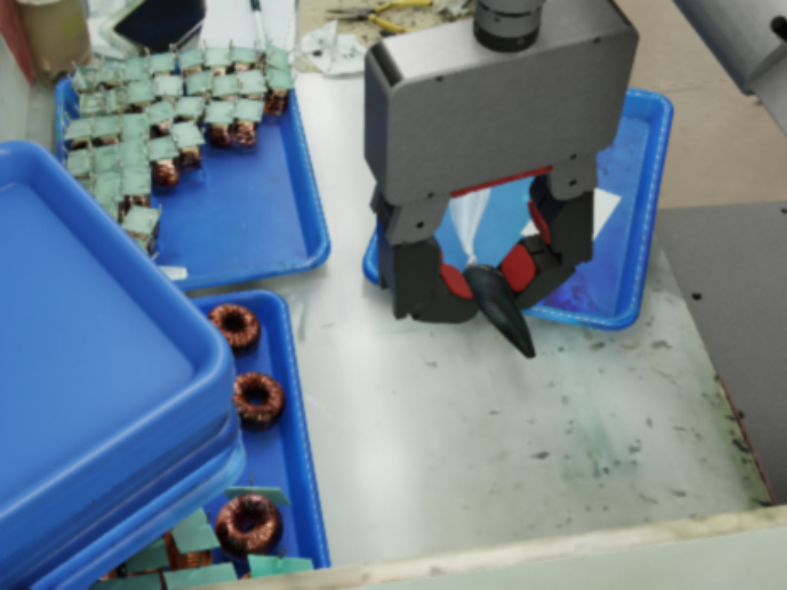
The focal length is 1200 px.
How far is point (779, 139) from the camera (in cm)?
235.3
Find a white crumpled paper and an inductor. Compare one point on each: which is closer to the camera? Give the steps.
White crumpled paper: at (343, 53), depth ~ 131.9 cm
Inductor: at (268, 538), depth ~ 88.7 cm
Depths: 88.7 < 131.9
Answer: inductor
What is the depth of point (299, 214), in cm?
115.9
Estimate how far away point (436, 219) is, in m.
0.852
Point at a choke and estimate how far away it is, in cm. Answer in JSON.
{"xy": [133, 180], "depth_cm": 113.0}
